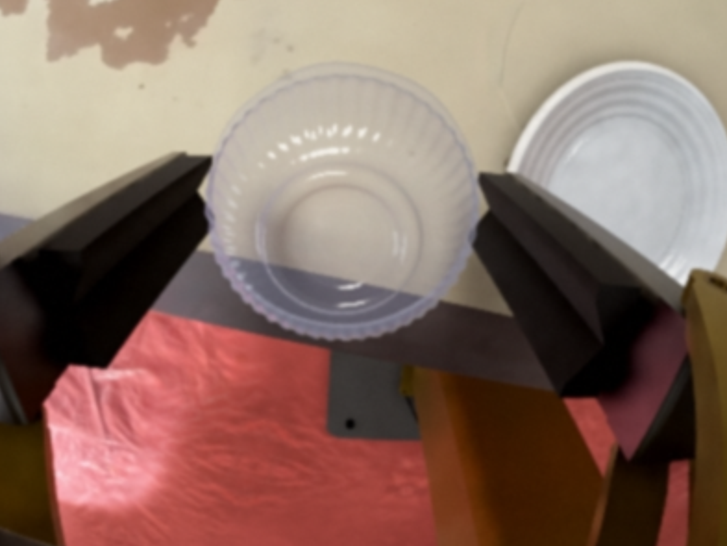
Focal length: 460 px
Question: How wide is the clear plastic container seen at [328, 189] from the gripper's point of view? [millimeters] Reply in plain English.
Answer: Something like 69 mm.

